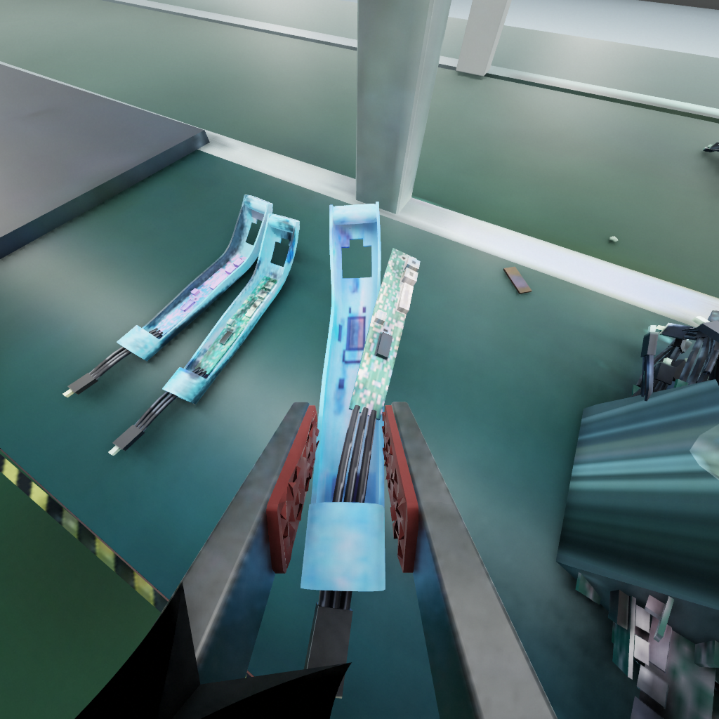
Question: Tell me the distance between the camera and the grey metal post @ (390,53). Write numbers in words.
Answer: One hundred seventy-six millimetres

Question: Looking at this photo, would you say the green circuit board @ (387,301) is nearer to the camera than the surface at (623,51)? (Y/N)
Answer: Y

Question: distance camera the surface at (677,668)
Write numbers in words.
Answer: Ninety-one millimetres

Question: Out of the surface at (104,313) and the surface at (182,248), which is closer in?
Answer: The surface at (104,313)

